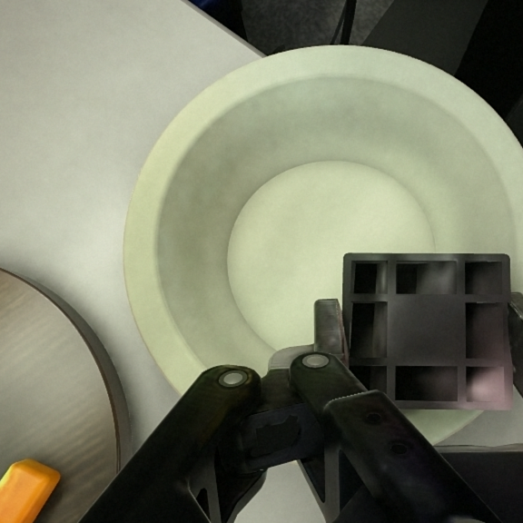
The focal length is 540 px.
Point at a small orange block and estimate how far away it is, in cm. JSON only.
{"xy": [25, 486], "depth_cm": 19.4}
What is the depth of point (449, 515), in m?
0.073
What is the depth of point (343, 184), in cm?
23.8
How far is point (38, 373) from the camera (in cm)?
21.2
